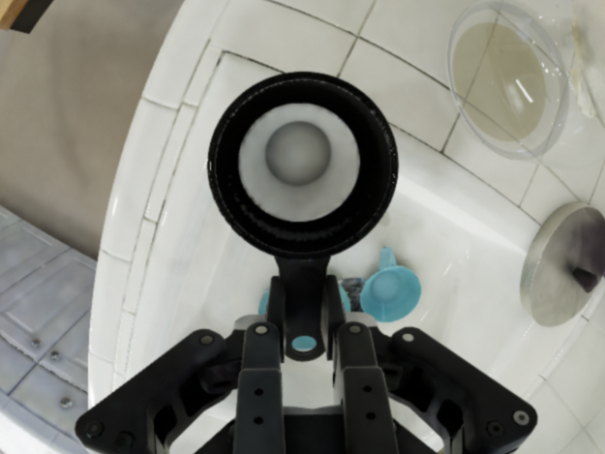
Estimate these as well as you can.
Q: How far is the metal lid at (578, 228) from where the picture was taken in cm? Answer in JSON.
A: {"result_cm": 25.3}
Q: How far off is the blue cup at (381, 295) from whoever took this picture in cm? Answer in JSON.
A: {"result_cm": 50.6}
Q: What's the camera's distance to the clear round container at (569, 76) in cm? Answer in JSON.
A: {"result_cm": 11.5}
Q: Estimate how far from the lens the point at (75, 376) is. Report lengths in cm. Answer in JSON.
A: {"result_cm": 63.5}
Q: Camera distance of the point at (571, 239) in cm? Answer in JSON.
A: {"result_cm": 25.6}
